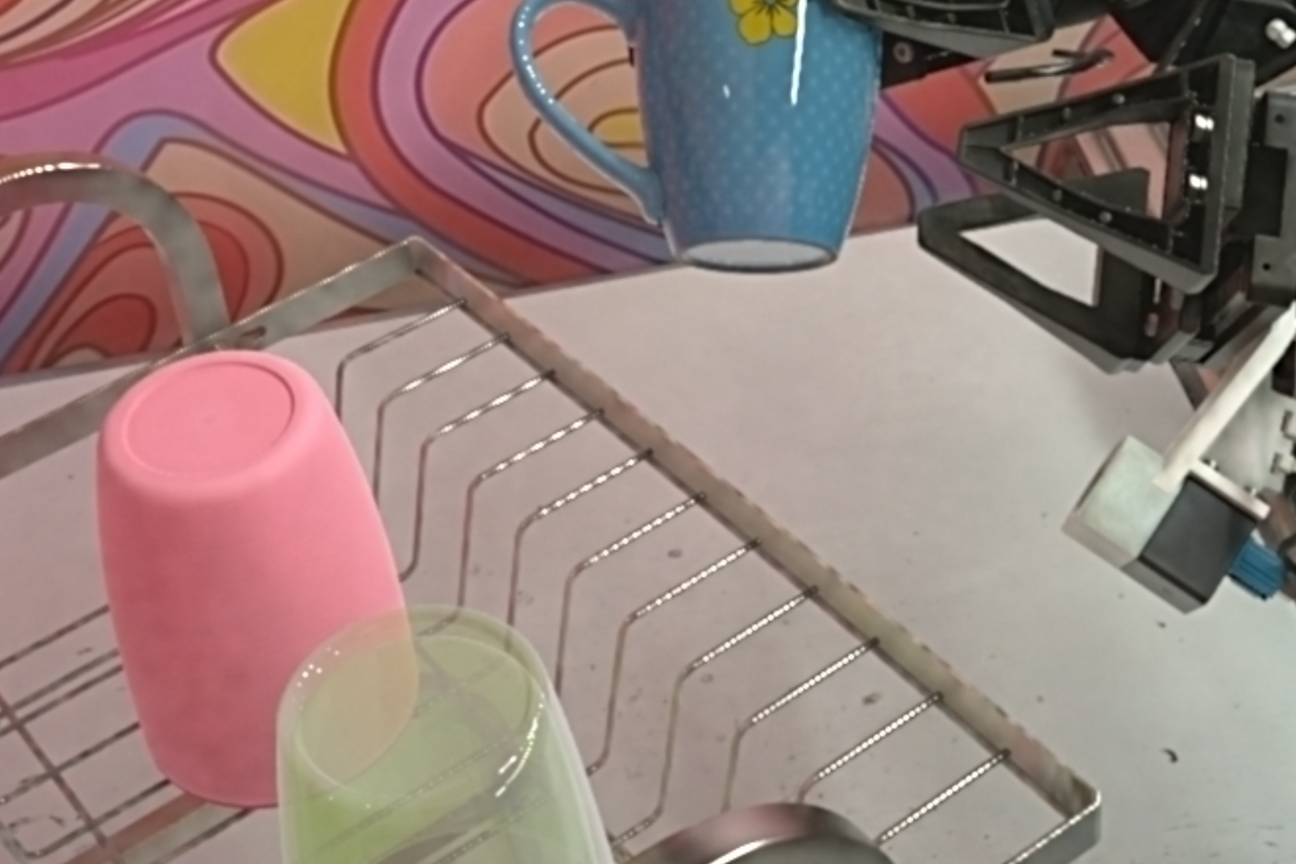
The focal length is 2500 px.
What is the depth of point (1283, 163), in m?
0.73
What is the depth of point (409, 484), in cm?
117.6
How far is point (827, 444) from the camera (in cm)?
116.2
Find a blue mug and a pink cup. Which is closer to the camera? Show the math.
Blue mug: at (766, 140), depth ~ 74.9 cm
Pink cup: at (270, 505), depth ~ 61.3 cm
Depths: 61.3 < 74.9
Closer: pink cup
